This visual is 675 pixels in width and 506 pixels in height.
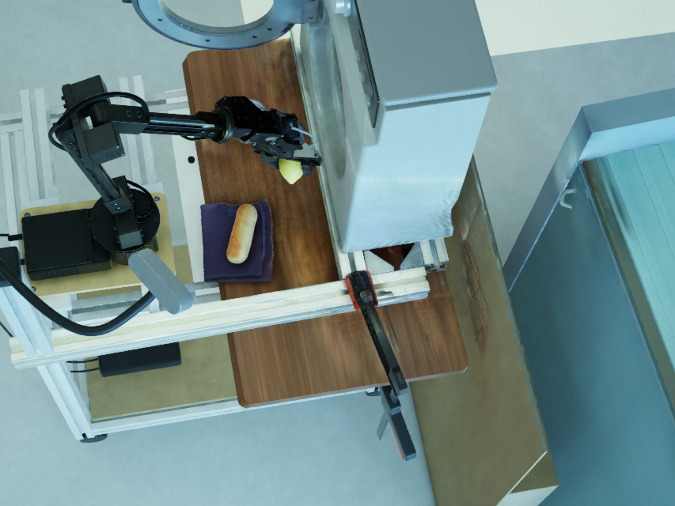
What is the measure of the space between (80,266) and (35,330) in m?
0.138

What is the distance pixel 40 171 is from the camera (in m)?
1.855

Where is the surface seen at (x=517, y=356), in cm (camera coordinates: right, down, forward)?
(24.7, 14.3, 166.3)

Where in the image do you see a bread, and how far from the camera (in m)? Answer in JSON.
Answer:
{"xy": [243, 241], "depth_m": 1.816}

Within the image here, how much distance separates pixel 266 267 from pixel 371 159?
1.215 feet

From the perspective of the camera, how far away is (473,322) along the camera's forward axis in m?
1.888

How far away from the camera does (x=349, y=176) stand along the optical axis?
1.641 metres

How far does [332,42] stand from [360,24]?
1.138 ft

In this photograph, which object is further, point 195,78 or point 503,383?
point 195,78

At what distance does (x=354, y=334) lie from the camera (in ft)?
5.937

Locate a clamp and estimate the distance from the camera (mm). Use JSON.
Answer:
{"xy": [358, 282], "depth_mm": 1771}

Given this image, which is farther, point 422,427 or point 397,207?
point 422,427

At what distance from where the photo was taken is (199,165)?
1.921 metres

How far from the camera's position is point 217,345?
95.39 inches

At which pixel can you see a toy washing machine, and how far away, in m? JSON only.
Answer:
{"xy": [435, 96], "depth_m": 1.419}

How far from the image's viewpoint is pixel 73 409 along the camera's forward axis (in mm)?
2244

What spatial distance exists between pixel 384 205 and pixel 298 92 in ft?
1.233

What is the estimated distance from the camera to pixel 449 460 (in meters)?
2.247

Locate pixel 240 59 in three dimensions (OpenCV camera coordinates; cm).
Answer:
(-15.9, -31.8, 198.6)

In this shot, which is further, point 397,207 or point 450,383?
point 450,383
